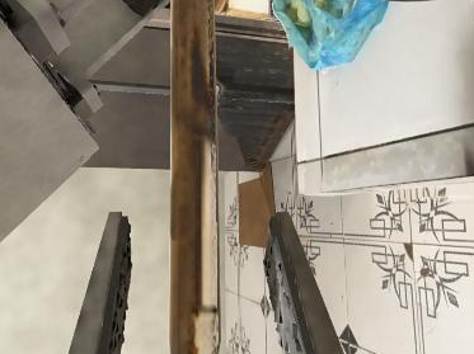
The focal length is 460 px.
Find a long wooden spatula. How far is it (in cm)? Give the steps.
Pixel: (198, 89)
Endpoints: (170, 152), (218, 152)
Apparent size = 218 - 170 = 48 px
True size: about 1.6 cm
Distance from the camera = focal length * true size / apparent size = 460 * 1.6 / 48 = 15.3 cm
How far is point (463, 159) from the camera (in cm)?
48.4
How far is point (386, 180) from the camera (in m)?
0.596
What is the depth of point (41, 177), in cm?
21.7
